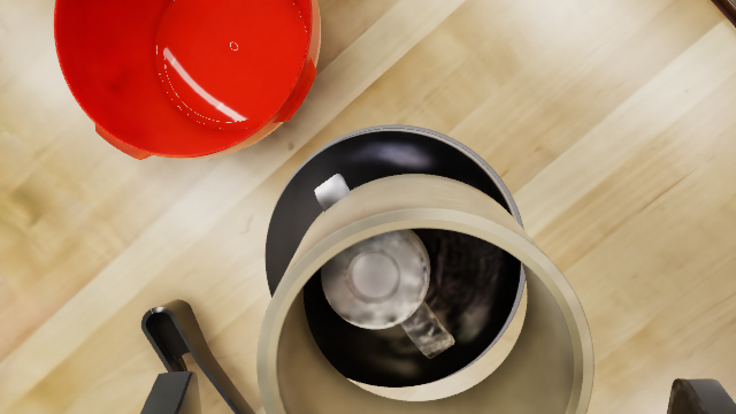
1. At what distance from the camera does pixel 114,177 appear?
About 44.3 cm from the camera.
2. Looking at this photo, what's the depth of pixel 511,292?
Looks like 17.8 cm.
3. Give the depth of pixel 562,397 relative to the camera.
About 13.7 cm from the camera.
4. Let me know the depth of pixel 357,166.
It's roughly 17.7 cm from the lens.
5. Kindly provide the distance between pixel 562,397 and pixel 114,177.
They're about 36.9 cm apart.
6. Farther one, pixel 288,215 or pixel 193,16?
The farther one is pixel 193,16.
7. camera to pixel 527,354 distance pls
Roughly 16.7 cm from the viewpoint.
